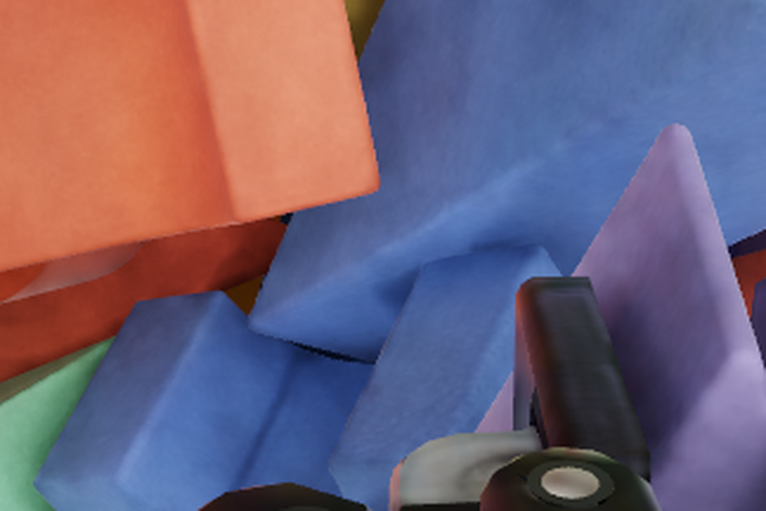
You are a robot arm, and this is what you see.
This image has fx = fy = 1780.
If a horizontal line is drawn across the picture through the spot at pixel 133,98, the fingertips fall below it.
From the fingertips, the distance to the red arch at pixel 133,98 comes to 8.5 centimeters.
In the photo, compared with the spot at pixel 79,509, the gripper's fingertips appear higher.
